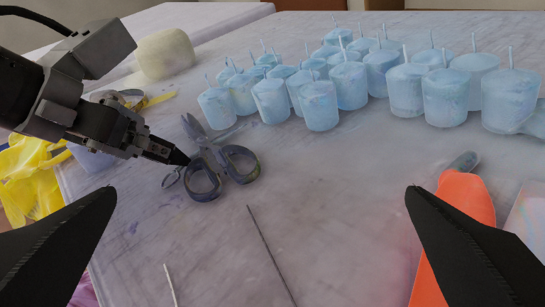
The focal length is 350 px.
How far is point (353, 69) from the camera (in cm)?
35.0
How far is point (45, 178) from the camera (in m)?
0.52
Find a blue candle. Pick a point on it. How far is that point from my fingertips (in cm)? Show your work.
Where the fingertips would meet: pixel (260, 176), depth ≈ 12.7 cm
Blue candle: pixel (324, 114), depth ≈ 33.9 cm
Forward = object depth − fingertip depth = 33.9 − 12.7 = 21.2 cm
Right of the fingertips ≈ 5.5 cm
Down from the fingertips ≈ -4.6 cm
Total distance = √(forward² + right² + down²) = √(21.2² + 5.5² + (-4.6)²) = 22.4 cm
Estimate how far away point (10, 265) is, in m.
0.07
